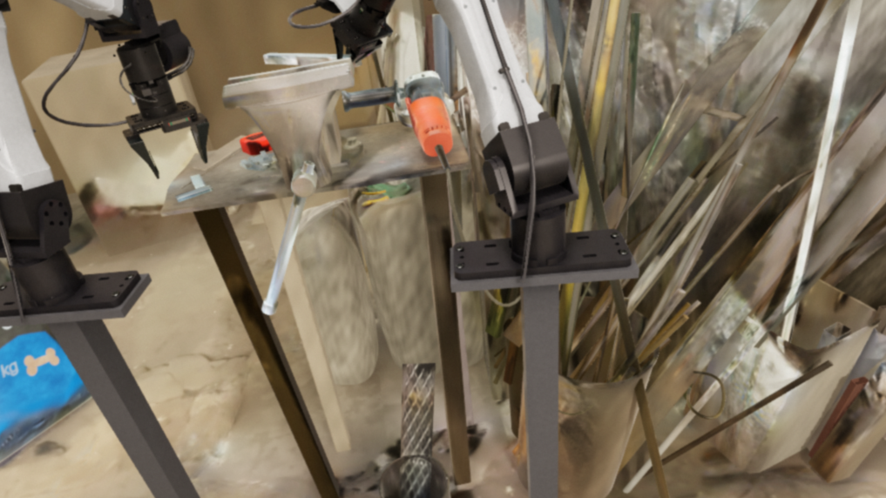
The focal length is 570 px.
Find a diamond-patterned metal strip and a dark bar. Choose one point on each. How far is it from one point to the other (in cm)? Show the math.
Diamond-patterned metal strip: at (418, 420), depth ≈ 131.4 cm
Dark bar: at (649, 427), depth ≈ 116.3 cm
Gap across the image ≈ 47.2 cm
Depth gap = 131.4 - 116.3 = 15.1 cm
Distance = √(gap across the image² + depth gap²) = √(47.2² + 15.1²) = 49.6 cm
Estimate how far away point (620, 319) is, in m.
1.14
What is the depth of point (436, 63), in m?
1.23
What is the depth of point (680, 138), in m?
1.16
